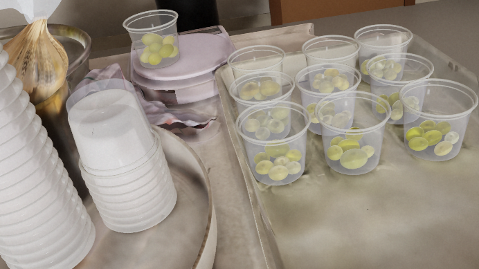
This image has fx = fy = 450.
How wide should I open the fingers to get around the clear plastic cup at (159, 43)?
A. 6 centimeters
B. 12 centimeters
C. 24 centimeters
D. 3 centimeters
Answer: A
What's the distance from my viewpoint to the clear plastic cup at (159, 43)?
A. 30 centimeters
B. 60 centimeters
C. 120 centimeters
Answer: B
